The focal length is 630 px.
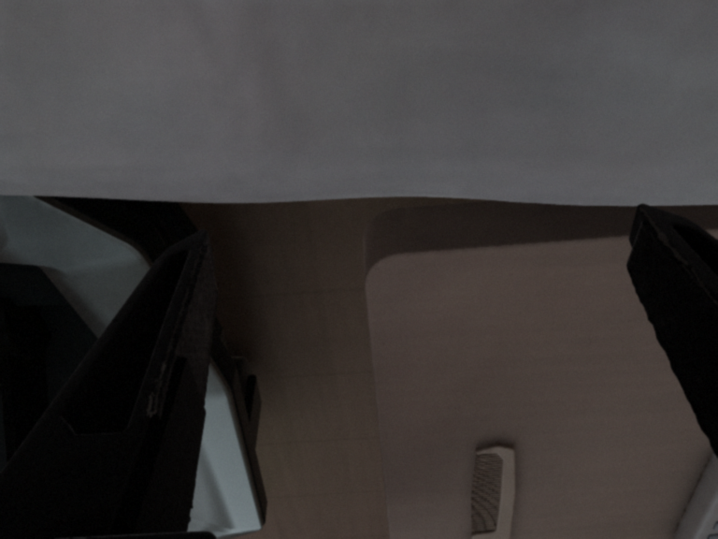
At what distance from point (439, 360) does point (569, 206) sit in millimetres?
98

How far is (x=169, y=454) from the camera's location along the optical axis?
79mm

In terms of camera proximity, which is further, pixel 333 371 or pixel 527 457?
pixel 333 371

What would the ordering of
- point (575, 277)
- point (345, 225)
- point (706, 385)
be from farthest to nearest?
1. point (345, 225)
2. point (575, 277)
3. point (706, 385)

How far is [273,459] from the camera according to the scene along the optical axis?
123.7cm

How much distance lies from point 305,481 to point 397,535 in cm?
90.1

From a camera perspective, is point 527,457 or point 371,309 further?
point 527,457

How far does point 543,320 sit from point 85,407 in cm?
24.9

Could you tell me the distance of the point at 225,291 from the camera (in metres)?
0.95

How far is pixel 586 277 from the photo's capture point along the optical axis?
28.3cm

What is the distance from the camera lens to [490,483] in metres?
0.39

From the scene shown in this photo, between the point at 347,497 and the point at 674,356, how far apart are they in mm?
1314

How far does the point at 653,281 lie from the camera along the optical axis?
10.9 cm

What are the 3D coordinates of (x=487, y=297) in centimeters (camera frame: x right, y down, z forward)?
(5.9, 1.3, 29.0)

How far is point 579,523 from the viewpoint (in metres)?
0.43

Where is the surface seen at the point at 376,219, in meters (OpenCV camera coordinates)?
(0.008, -0.024, 0.299)

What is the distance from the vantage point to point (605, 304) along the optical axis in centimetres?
29.4
